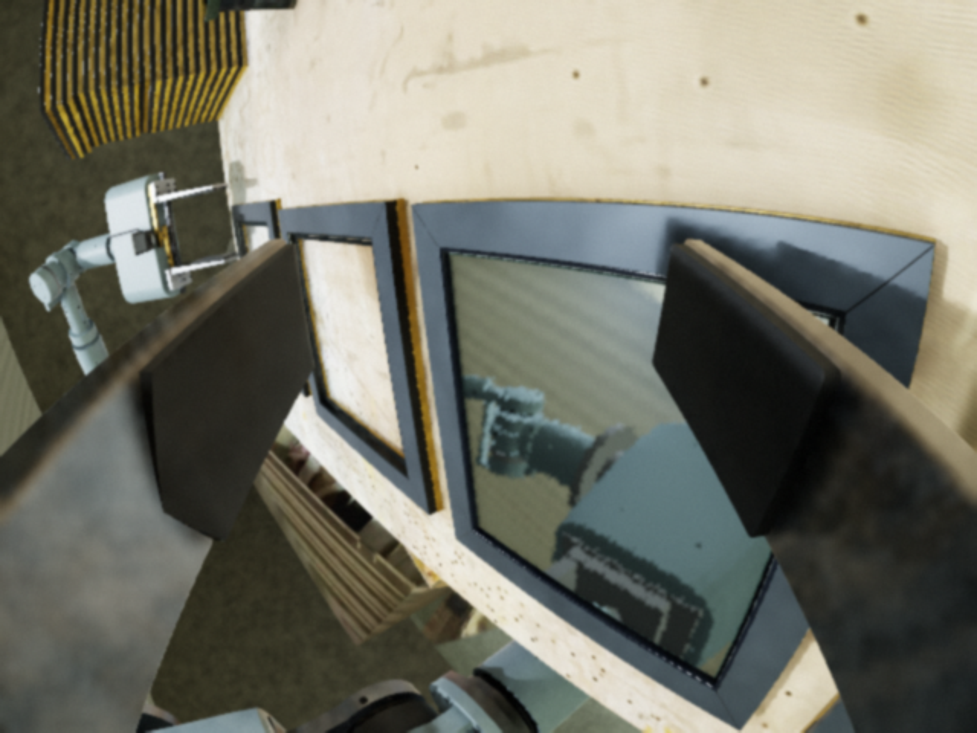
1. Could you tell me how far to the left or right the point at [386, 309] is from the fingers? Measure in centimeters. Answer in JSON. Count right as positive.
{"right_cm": -5.5}
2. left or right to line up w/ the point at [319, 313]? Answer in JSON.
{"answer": "left"}
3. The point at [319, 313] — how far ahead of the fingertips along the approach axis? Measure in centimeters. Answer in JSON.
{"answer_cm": 28.9}
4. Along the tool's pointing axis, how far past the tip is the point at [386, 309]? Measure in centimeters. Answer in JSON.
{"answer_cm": 16.3}
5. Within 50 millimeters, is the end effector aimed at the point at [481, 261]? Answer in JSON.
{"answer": true}
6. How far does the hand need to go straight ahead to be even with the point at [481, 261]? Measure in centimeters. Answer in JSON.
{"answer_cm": 10.4}
